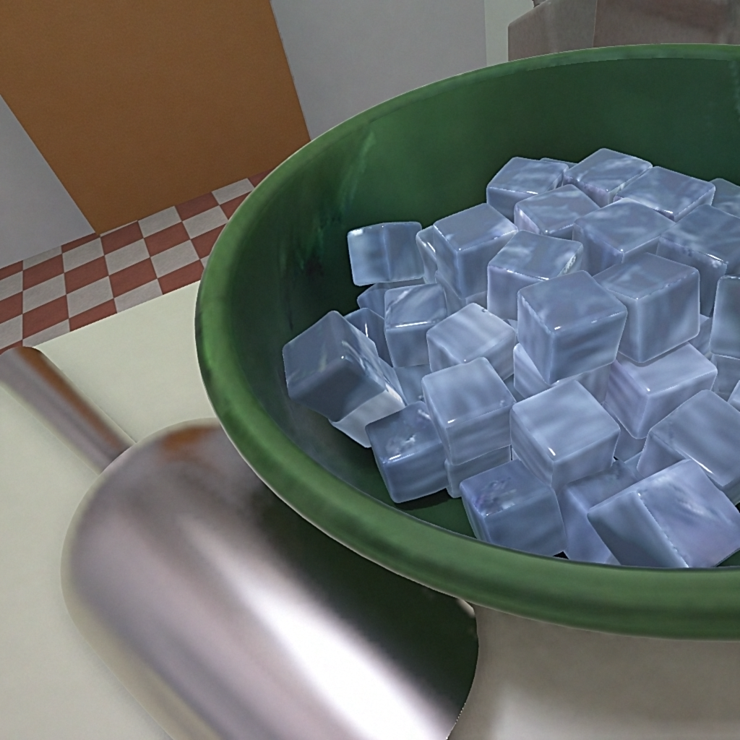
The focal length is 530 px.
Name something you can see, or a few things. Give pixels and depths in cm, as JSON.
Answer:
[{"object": "ice cube", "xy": [341, 353], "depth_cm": 12.1}]

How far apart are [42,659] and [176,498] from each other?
6.4cm

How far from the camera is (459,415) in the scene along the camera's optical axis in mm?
121

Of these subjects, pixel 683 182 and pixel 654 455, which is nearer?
pixel 654 455

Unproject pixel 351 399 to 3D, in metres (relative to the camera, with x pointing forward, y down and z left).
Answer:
(0.130, 0.007, 0.005)

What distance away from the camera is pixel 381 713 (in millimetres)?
92

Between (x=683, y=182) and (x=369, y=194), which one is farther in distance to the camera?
(x=369, y=194)

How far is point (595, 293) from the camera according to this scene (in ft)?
0.382

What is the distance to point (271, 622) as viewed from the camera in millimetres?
105

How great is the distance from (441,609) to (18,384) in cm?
17.2

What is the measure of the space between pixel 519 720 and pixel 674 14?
1.743 feet

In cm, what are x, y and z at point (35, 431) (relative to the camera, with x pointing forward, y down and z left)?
(20.1, 2.3, 12.7)

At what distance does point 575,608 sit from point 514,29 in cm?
82.1

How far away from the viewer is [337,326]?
0.416ft

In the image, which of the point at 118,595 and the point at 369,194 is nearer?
the point at 118,595

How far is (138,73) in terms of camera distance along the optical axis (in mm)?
1641

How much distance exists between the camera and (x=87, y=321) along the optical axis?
156.5 centimetres

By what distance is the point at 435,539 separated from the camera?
7.2 centimetres
